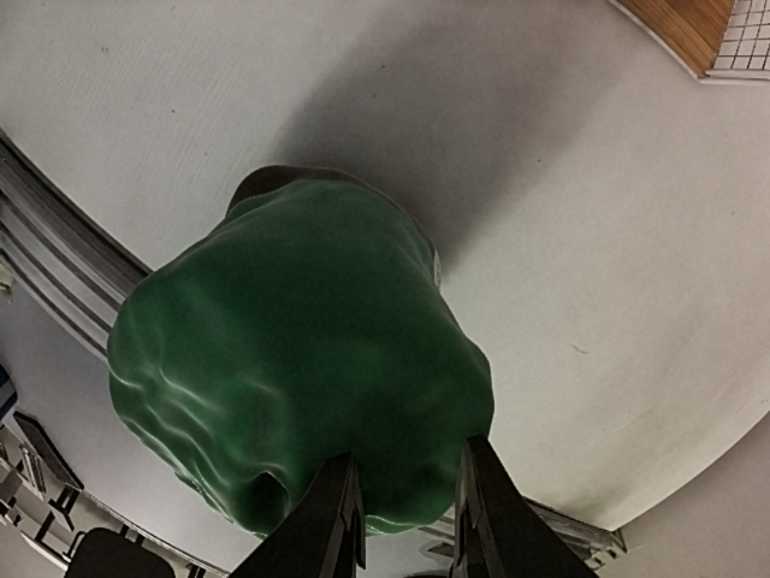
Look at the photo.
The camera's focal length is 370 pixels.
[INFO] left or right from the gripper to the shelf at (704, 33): Right.
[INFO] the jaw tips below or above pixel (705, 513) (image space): Above.
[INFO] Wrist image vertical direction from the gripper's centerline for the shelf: Up.
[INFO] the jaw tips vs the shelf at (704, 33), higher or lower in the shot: Lower.
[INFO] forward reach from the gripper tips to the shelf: 0.127 m.
